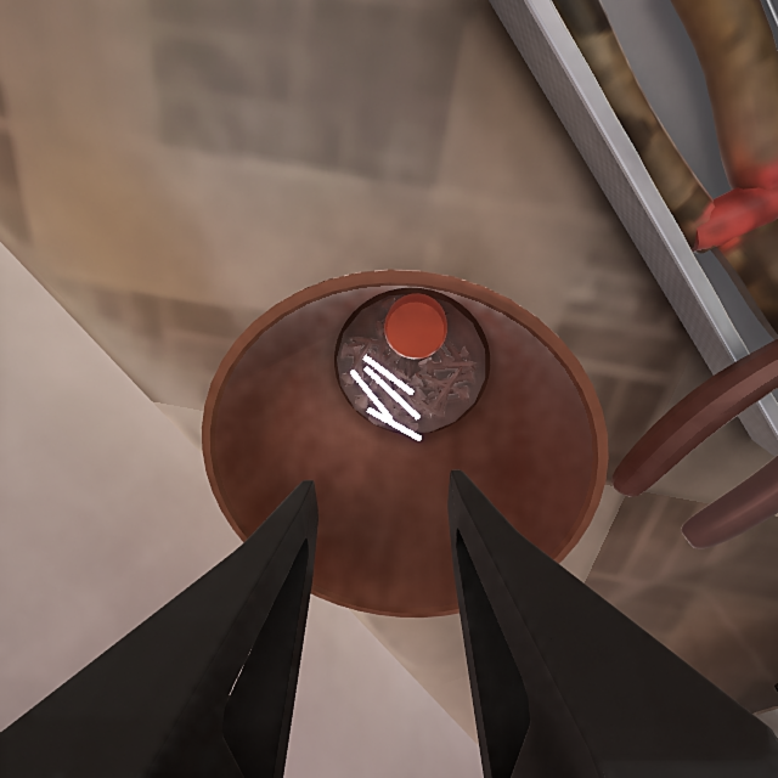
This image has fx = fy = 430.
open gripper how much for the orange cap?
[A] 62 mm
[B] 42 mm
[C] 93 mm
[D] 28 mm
D
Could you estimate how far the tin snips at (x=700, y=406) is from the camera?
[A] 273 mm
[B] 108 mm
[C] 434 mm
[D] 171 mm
D
